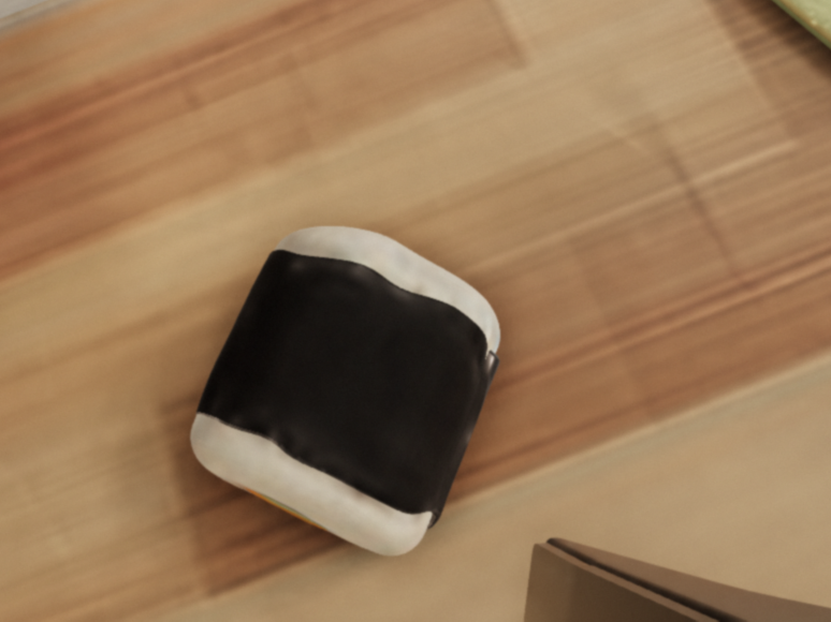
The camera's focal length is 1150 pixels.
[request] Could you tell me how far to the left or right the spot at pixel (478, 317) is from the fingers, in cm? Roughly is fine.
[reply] right 3
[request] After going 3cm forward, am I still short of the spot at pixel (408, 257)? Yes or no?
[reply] Yes.
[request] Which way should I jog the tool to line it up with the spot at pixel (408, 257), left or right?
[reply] right
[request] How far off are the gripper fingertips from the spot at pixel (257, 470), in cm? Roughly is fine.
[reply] 3
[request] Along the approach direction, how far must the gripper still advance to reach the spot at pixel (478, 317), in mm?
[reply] 46
